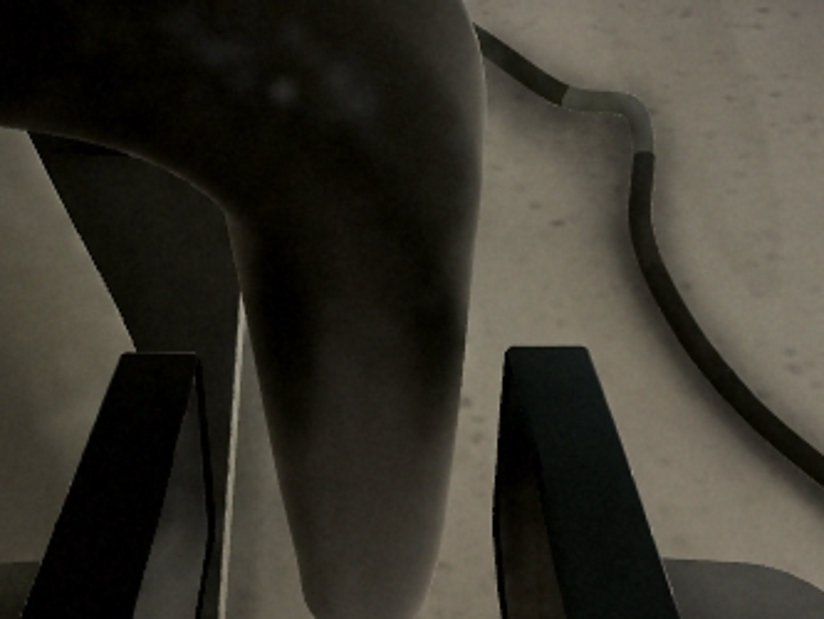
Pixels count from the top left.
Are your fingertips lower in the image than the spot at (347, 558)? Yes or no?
no
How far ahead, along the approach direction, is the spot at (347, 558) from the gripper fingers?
8mm
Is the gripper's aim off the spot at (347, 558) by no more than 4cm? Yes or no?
yes
